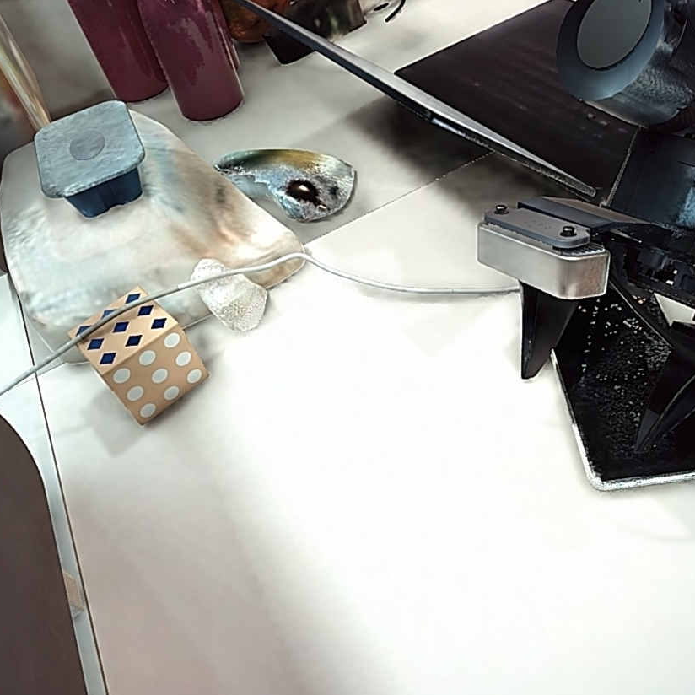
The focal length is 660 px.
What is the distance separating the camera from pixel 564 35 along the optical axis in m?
0.305

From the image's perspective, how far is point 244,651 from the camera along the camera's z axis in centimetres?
34.9

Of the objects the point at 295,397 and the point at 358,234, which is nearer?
the point at 295,397

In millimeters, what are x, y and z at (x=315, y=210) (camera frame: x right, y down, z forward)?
(-28, -120, 571)

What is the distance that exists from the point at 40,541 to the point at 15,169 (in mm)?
365

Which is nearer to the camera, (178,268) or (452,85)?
(178,268)

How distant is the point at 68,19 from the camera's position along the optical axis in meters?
1.080

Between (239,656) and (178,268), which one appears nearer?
(239,656)

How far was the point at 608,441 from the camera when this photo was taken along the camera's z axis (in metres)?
0.368

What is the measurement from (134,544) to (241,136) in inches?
18.13

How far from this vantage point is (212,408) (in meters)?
0.463

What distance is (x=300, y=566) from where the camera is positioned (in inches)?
14.68

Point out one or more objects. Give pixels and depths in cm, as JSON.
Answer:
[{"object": "patterned cube", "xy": [157, 356], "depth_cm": 44.2}, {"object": "bottle", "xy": [170, 18], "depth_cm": 66.0}]

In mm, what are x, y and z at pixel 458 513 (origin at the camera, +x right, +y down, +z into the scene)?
(63, 94, 372)

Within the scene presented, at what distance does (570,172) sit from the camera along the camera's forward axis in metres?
0.524

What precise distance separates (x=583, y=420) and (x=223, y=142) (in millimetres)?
501

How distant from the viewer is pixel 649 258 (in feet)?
1.050

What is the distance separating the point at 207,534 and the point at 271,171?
0.327 m
